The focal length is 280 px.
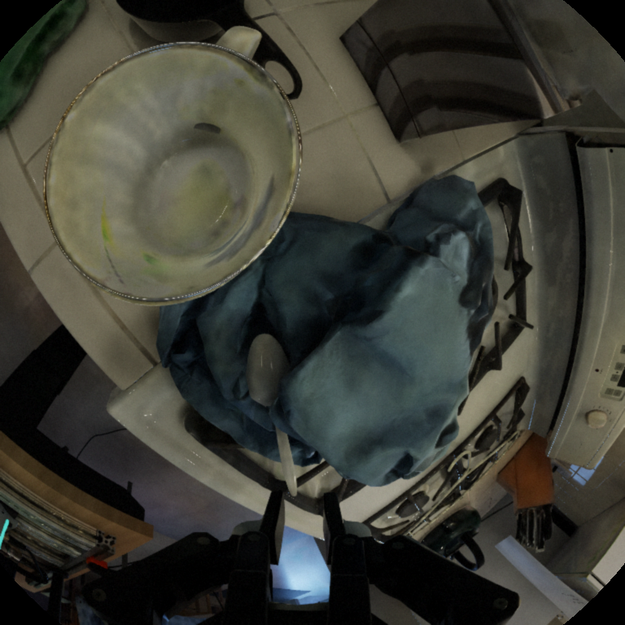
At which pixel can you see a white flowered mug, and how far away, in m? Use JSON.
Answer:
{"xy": [148, 198], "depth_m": 0.138}

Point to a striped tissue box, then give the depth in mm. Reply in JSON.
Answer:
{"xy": [465, 53], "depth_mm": 86}

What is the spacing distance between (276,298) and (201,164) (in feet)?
0.322

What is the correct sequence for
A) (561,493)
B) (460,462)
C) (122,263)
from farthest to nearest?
(561,493), (460,462), (122,263)

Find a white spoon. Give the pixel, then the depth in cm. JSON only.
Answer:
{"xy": [264, 356], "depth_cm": 16.0}

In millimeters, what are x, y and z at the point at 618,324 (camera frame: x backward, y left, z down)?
(-209, -422, 16)

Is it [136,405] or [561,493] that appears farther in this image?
[561,493]

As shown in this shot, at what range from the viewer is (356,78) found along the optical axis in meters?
0.162

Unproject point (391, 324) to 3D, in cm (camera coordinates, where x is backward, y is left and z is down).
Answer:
(-13.7, -4.1, 0.6)

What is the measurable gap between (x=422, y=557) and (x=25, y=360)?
0.644m

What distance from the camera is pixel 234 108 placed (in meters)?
0.094

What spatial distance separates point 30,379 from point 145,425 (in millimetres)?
398

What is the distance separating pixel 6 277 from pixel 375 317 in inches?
58.65

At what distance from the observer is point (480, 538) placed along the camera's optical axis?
0.832m

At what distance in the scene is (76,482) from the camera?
0.261m

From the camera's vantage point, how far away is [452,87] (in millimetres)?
113

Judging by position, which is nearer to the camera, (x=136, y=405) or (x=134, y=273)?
(x=134, y=273)

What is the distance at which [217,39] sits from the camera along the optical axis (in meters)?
0.119

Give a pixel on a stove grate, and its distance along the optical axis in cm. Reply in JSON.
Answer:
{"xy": [507, 200], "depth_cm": 26.3}

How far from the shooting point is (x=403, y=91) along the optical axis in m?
0.146

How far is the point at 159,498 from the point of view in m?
1.304
